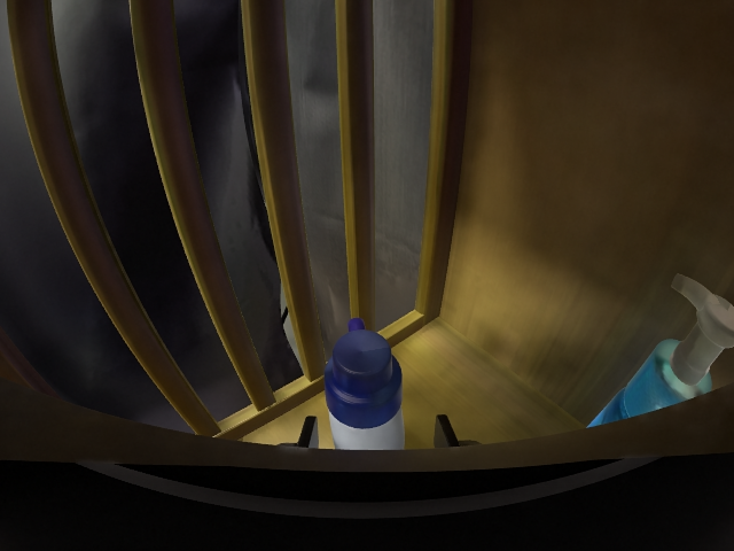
> Pixel <677, 382> vs pixel <410, 455>, which is nearer the lens?
pixel <410, 455>
> Distance of pixel <334, 385> relative to pixel <677, 382>? (in inches)
6.6 inches
> depth from camera for pixel <295, 518>
(in inches)
0.8 inches
> Given 2.2 inches, is pixel <634, 413> nearer the camera than that? Write 1 for yes and 0 for no.
0
> Please determine whether pixel <86, 457> is closer to the camera than pixel <360, 406>. Write 1 for yes and 0 for no.
1
> Let me know the depth of pixel <334, 385>. (in inches)
5.8 inches
